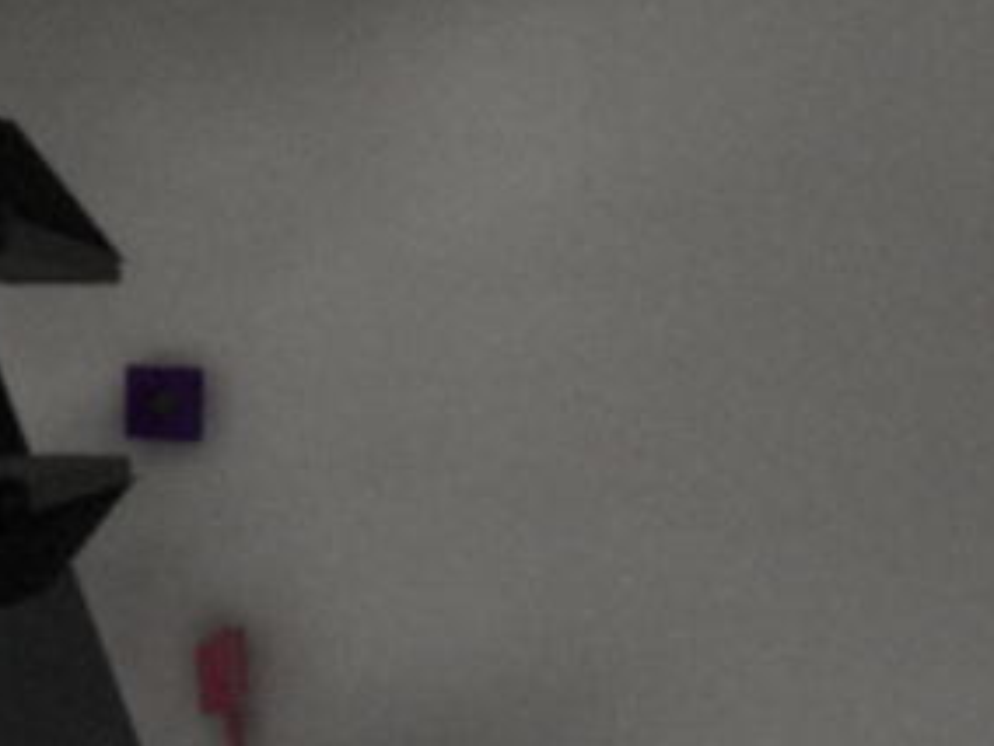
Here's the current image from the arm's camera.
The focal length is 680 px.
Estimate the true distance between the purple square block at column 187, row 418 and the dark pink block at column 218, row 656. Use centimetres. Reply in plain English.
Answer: The distance is about 7.0 cm.
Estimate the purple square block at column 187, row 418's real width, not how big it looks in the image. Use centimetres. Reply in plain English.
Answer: I'd say 2.3 cm.
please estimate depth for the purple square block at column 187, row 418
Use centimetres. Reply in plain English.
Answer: I'd say 20.2 cm.
